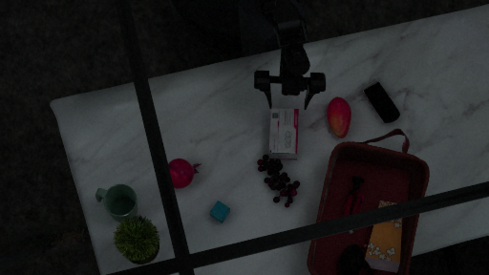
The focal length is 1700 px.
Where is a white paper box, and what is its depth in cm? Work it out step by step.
Location: (282, 128)
Edges: (283, 159), (284, 108)
Size in pixels = √((284 − 283)² + (159 − 108)²) = 51 px
Physical size ≈ 13.7 cm
Distance from the camera = focal length × physical size / size in pixels = 1700 × 13.7 / 51 = 456.7 cm
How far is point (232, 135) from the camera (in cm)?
468.2
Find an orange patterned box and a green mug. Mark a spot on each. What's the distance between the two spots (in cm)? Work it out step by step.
Orange patterned box: at (381, 237), depth ≈ 450.2 cm
Green mug: at (118, 200), depth ≈ 463.1 cm
Offset across the image ≈ 71.2 cm
Depth offset = 463.1 − 450.2 = 12.9 cm
Distance = √(offset across the image² + depth offset²) = √(71.2² + 12.9²) = 72.4 cm
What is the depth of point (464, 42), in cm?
474.3
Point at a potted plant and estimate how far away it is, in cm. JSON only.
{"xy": [144, 247], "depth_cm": 437.8}
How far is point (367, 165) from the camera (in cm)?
463.5
